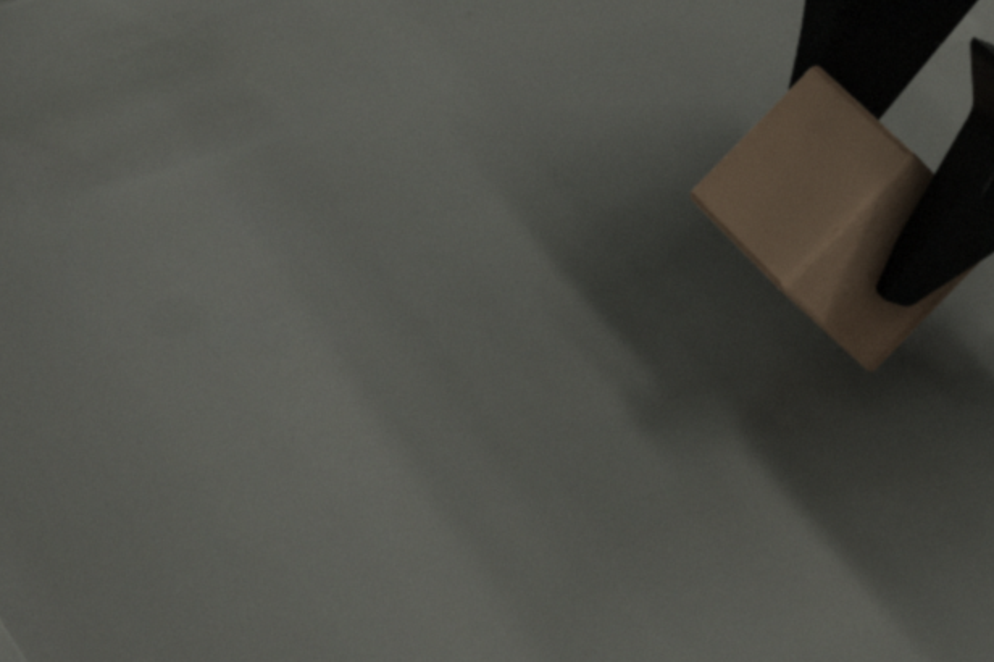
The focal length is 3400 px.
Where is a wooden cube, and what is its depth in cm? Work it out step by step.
Pixel: (794, 196)
Edge pixels: (776, 287), (910, 150)
Apparent size = sqrt((910 - 776)^2 + (287 - 150)^2) = 192 px
Physical size ≈ 4.5 cm
Depth = focal length * physical size / apparent size = 3400 * 4.5 / 192 = 79.7 cm
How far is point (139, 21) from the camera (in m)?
0.992
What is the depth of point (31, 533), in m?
0.812
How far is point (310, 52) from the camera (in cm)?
97.8
